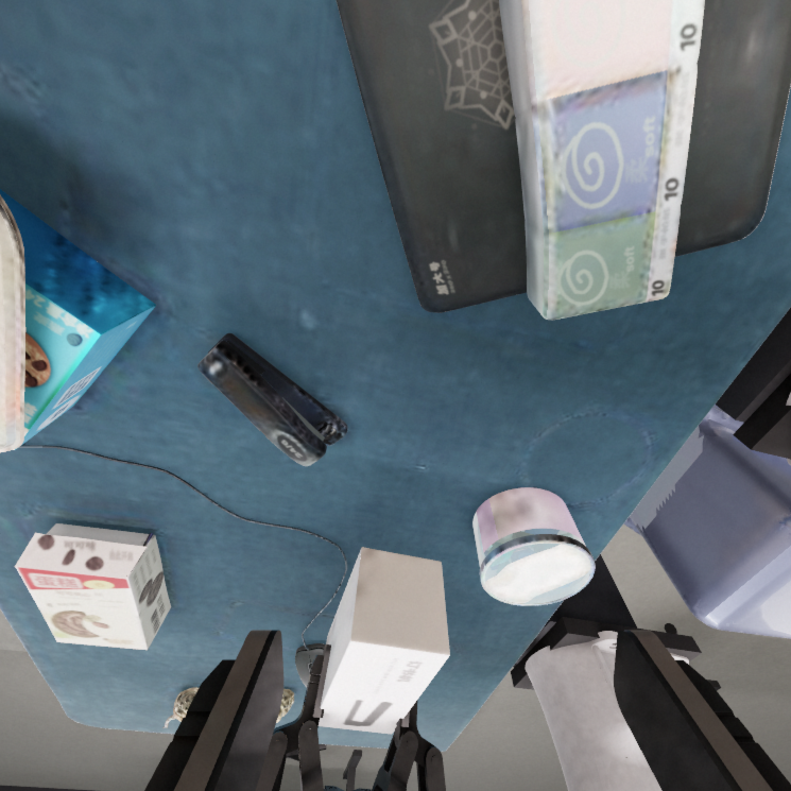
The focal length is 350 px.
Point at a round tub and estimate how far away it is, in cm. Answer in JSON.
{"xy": [497, 516], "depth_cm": 32.8}
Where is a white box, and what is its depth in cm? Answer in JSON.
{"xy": [380, 664], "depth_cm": 20.8}
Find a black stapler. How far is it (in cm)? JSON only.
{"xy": [234, 371], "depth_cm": 24.3}
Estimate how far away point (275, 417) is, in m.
0.251
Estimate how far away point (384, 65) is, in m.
0.187
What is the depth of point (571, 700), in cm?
43.0
